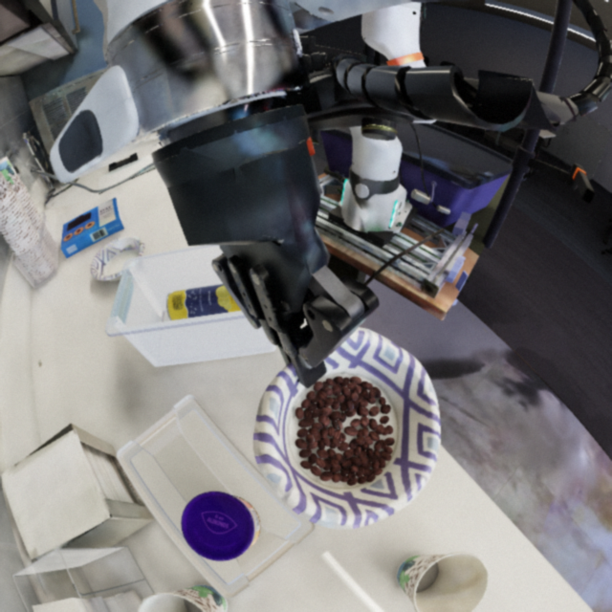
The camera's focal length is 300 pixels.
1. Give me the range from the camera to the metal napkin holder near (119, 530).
Estimated at 0.257 metres.
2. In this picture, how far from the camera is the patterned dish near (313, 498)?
0.179 metres or so.
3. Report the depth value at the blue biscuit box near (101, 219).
About 0.694 metres.
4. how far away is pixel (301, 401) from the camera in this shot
That's 0.231 metres.
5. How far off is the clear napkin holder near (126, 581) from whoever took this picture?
About 0.212 metres from the camera.
